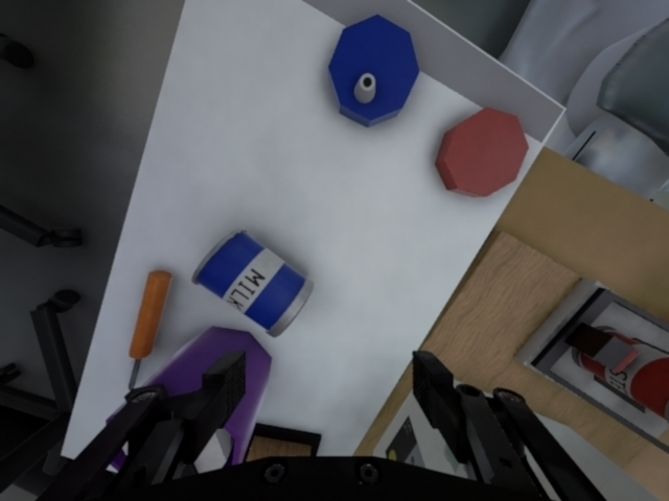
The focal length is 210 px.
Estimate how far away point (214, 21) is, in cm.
15.6
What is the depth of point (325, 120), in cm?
17.1
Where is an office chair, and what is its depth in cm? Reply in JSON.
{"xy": [46, 320], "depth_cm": 51.6}
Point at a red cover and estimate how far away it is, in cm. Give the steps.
Pixel: (480, 160)
Edge pixels: (463, 121), (501, 187)
Size in pixels = √((501 - 463)² + (187 - 121)²) = 76 px
True size ≈ 5.9 cm
Distance = focal length · true size / size in pixels = 210 · 5.9 / 76 = 16.3 cm
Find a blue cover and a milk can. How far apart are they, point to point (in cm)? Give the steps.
Blue cover: at (373, 67), depth ≈ 14.9 cm
Milk can: at (250, 268), depth ≈ 14.7 cm
Difference in the image plane ≈ 16.4 cm
Depth difference = 14.9 - 14.7 = 0.2 cm
Straight-line distance = √(difference in the image plane² + depth difference²) = √(16.4² + 0.2²) = 16.4 cm
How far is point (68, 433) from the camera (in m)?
0.232
